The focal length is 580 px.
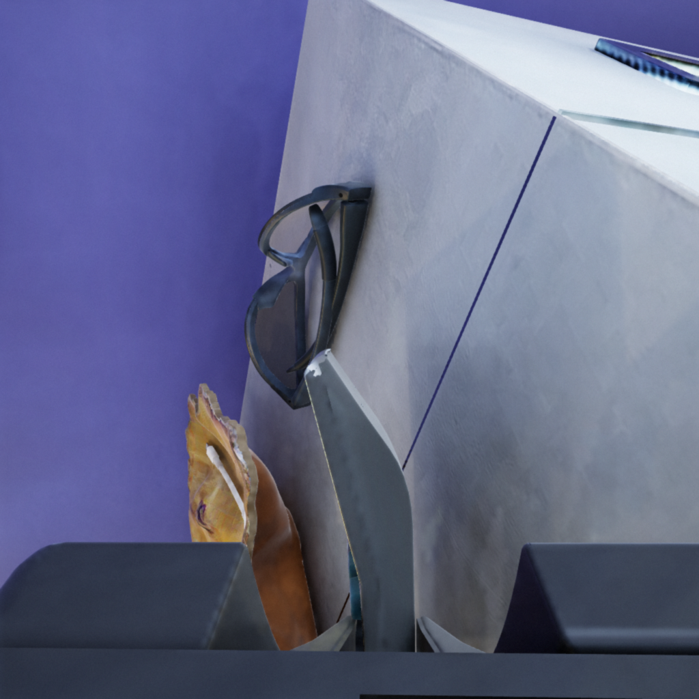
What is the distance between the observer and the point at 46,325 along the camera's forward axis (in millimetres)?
424

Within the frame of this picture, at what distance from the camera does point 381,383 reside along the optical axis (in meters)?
0.258

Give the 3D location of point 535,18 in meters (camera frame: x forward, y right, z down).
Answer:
(0.411, 0.132, -0.234)

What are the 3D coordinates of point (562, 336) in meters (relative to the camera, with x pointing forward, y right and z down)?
(0.158, 0.058, -0.003)

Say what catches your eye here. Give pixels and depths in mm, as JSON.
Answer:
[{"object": "black folded sunglasses", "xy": [311, 211], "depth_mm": 264}]

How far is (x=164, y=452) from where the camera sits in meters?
0.544

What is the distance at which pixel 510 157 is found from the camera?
0.174 m

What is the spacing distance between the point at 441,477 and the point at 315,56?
234 millimetres

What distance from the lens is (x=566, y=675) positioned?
37 millimetres

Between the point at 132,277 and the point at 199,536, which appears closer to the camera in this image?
the point at 132,277

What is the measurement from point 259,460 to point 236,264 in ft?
0.585

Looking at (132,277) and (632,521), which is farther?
(132,277)

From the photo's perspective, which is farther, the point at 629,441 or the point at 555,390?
the point at 555,390

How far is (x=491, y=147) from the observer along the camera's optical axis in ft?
0.596

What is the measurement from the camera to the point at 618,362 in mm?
141

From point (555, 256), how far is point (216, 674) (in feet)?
0.475

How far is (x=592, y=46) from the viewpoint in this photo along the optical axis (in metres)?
0.332

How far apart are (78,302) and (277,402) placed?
0.537 feet
